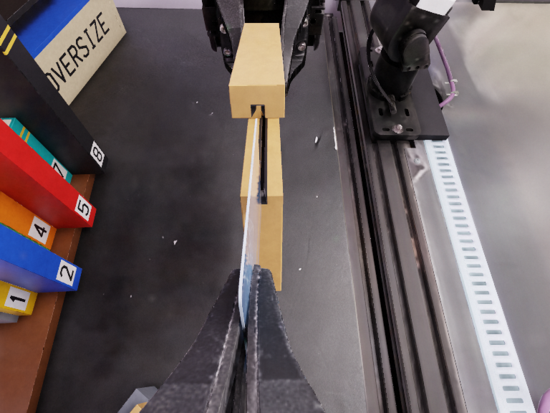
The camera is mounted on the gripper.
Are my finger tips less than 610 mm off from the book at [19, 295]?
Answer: yes
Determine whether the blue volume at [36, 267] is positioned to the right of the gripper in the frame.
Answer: no
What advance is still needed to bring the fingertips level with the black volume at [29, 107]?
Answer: 243 mm
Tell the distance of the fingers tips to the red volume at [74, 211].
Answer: 334 mm
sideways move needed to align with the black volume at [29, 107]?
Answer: left by 244 mm
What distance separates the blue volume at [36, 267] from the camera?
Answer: 291 mm
